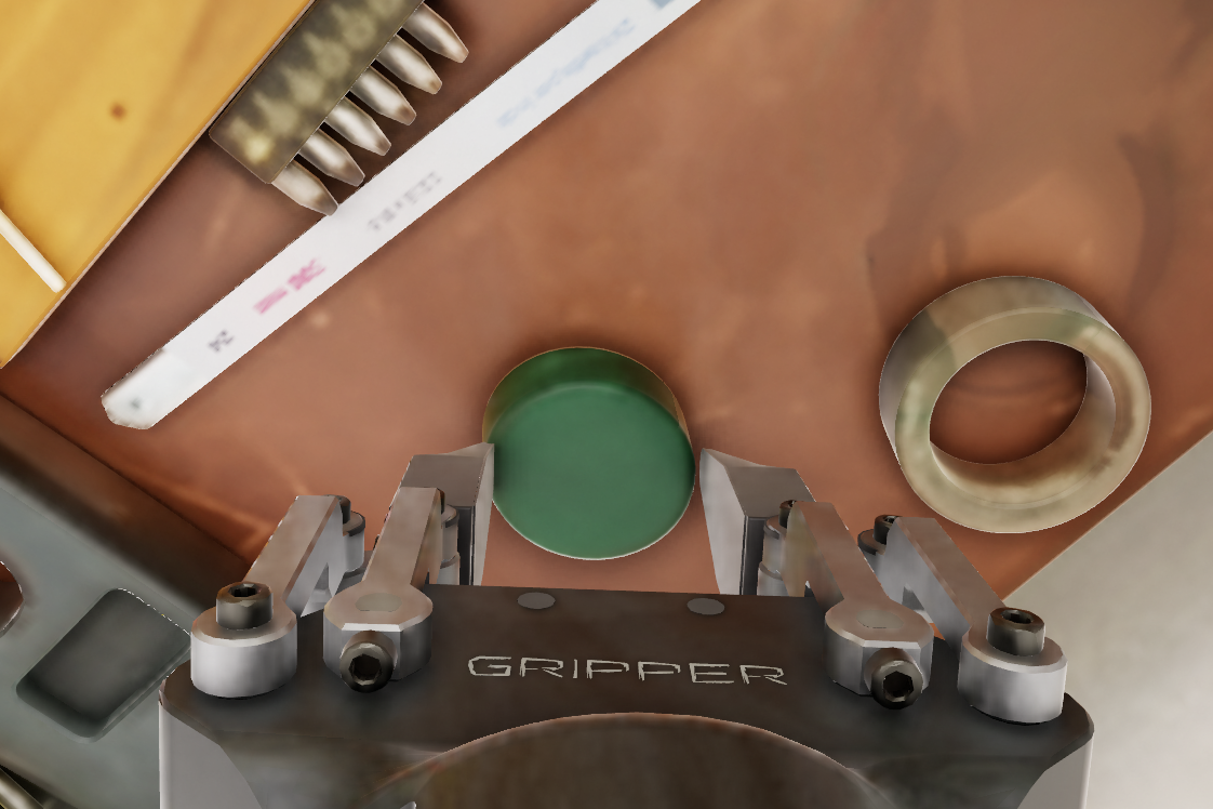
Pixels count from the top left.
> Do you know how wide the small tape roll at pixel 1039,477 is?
around 4.8 centimetres
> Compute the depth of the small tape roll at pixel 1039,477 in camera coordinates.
around 23.6 centimetres
